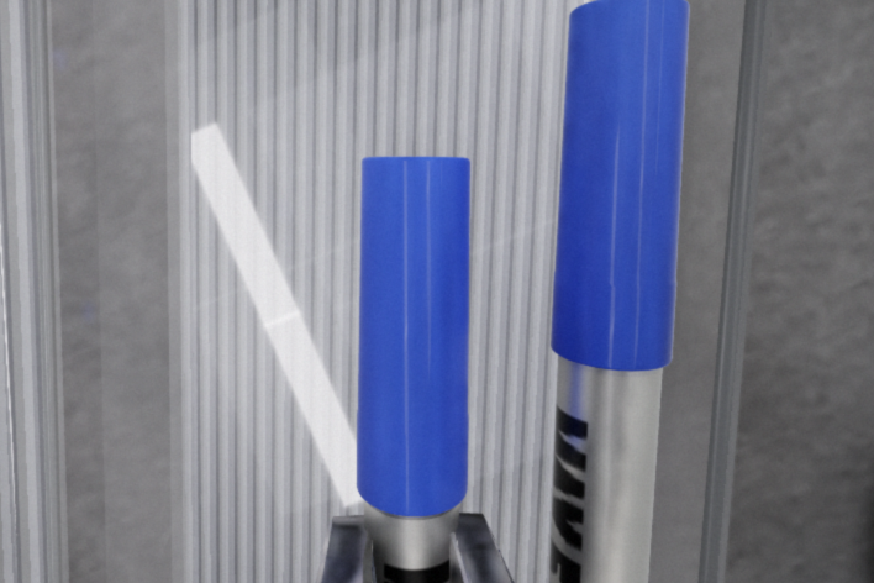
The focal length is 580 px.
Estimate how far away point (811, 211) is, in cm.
9.7
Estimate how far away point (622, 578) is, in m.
0.08
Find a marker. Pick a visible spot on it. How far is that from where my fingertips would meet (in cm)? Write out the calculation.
Where the fingertips would meet: pixel (410, 579), depth ≈ 9.0 cm
Marker: pixel (620, 536), depth ≈ 8.0 cm
Ahead = object depth − fingertip depth = 8.0 − 9.0 = -1.0 cm
Right of the fingertips ≈ 2.8 cm
Down from the fingertips ≈ -1.2 cm
Distance = √(ahead² + right² + down²) = √((-1.0)² + 2.8² + (-1.2)²) = 3.2 cm
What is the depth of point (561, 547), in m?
0.09
